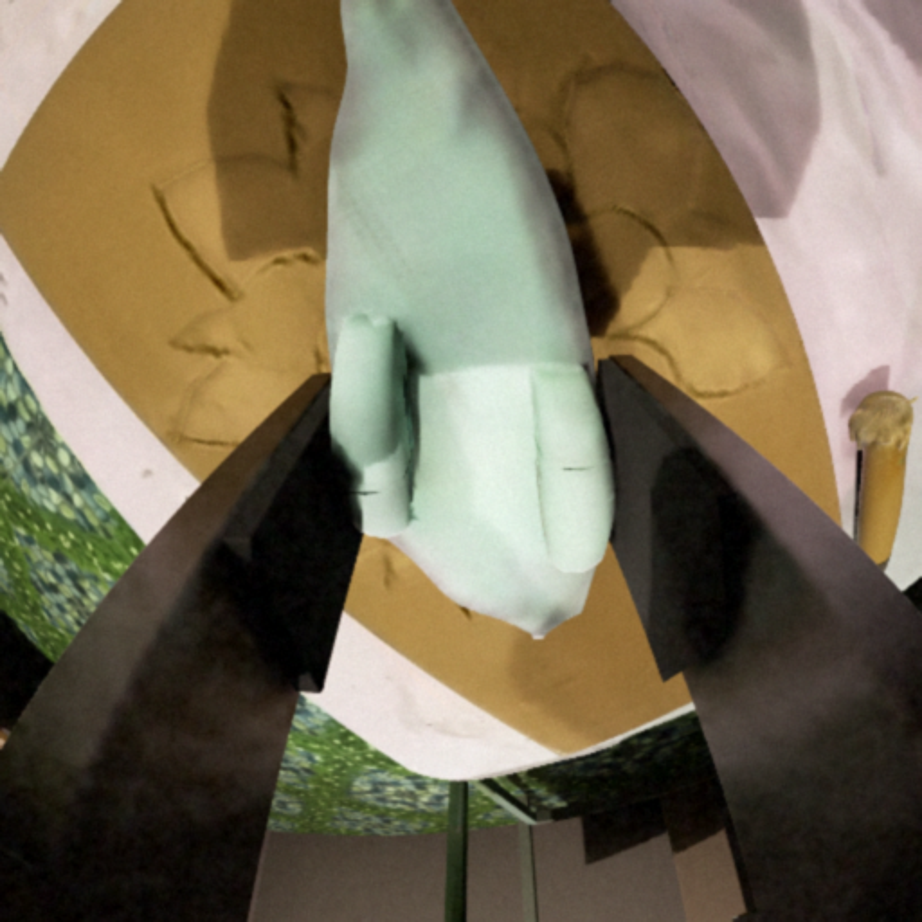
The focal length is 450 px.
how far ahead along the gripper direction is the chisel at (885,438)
36 millimeters along the approach axis.
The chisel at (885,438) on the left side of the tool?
no
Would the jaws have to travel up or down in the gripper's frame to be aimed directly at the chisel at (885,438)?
You'd move down.
